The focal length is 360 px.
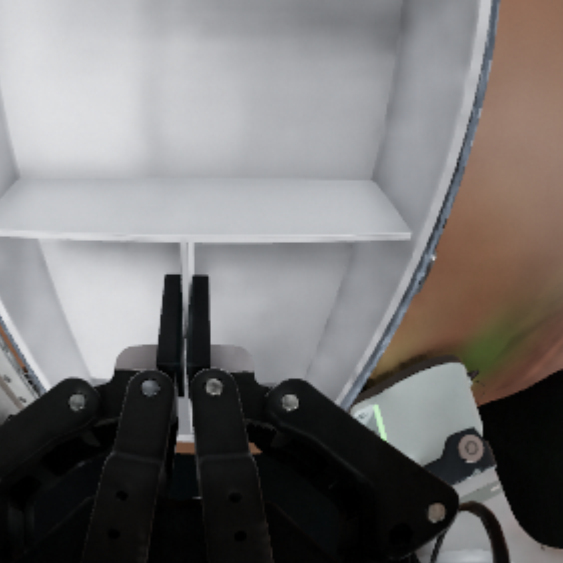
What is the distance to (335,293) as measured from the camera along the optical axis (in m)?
0.167

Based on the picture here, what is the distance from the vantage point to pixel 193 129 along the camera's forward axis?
10.1cm

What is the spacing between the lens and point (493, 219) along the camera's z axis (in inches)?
11.57

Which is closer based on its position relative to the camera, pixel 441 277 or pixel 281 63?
pixel 281 63

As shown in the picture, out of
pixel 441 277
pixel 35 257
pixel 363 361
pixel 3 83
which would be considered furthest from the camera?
pixel 441 277

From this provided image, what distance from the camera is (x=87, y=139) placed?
0.096m

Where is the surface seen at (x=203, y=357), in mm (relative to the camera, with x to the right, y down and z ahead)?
(-21, 21, 97)

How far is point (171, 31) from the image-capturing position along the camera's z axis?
0.257 feet

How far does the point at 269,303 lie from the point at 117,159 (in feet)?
0.300

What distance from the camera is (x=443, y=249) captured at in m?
0.304

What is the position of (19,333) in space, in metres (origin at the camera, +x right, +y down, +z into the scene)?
(-0.096, 0.025, 0.111)

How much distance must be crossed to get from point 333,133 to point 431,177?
0.120ft

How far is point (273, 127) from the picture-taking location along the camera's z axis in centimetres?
10.5

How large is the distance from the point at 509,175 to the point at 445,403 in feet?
0.828

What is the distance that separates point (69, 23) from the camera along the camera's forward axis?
69 mm

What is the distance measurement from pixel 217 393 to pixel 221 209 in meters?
0.052

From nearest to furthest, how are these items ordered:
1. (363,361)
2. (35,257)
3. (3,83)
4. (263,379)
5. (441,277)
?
(3,83) < (35,257) < (363,361) < (263,379) < (441,277)

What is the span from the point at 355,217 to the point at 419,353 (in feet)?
1.205

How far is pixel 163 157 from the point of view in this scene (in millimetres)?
106

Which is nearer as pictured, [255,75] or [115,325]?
[255,75]

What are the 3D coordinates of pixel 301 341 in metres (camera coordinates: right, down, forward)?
(0.011, 0.032, 0.190)

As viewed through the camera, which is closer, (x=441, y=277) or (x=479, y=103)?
(x=479, y=103)

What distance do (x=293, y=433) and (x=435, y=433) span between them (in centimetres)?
35.7
